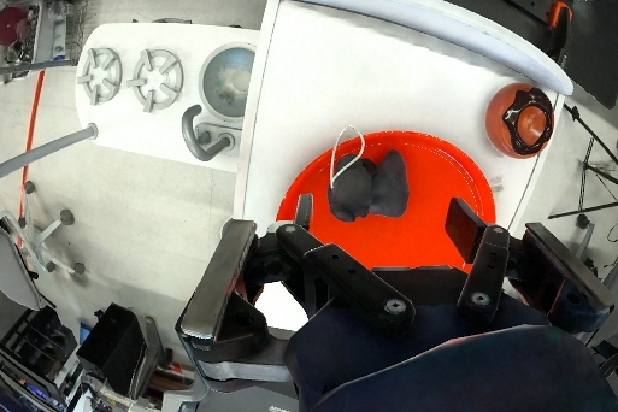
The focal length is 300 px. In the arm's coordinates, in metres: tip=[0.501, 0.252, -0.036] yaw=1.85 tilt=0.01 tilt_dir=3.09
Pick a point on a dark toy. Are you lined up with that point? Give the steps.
Dark toy: pixel (351, 195)
Spot straight below the gripper: (375, 191)
Offset right in the image ≈ -0.017 m
Offset up in the image ≈ 0.000 m
Image right, in the arm's axes = (cos(yaw), sin(yaw)) = (cos(1.85), sin(1.85)) = (-0.276, 0.961)
Image up, in the arm's axes = (-sin(yaw), cos(yaw)) = (-0.961, -0.276)
Move = offset right × image right + offset up × image up = -0.017 × (-0.276, 0.961) + 0.000 × (-0.961, -0.276) = (0.005, -0.016) m
Target = tip + move = (0.501, 0.252) + (0.005, -0.016) = (0.506, 0.236) m
Length of the move = √(0.005² + (-0.016)²) = 0.017 m
Lined up (within 0.02 m)? 0.017 < 0.02, so yes
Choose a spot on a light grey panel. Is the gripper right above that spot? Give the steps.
Light grey panel: pixel (430, 15)
Spot straight below the gripper: (375, 191)
Offset right in the image ≈ 0.024 m
Offset up in the image ≈ 0.113 m
Image right, in the arm's axes = (cos(yaw), sin(yaw)) = (cos(1.85), sin(1.85)) = (-0.276, 0.961)
Image up, in the arm's axes = (-sin(yaw), cos(yaw)) = (-0.961, -0.276)
Move = offset right × image right + offset up × image up = 0.024 × (-0.276, 0.961) + 0.113 × (-0.961, -0.276) = (-0.115, -0.008) m
Target = tip + move = (0.501, 0.252) + (-0.115, -0.008) = (0.386, 0.244) m
Length of the move = √((-0.115)² + (-0.008)²) = 0.115 m
Lined up (within 0.02 m)? 0.115 ≥ 0.02, so no
